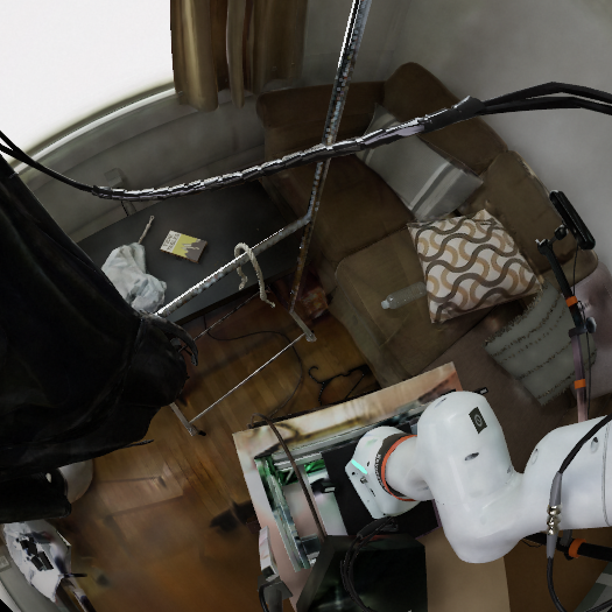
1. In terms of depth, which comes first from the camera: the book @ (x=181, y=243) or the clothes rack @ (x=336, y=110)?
That's the clothes rack.
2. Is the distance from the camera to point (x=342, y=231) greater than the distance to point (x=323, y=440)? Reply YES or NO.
YES
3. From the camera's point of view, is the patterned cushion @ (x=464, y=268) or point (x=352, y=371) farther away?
Point (x=352, y=371) is deeper.
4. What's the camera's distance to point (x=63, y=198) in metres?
About 1.166 metres from the camera.
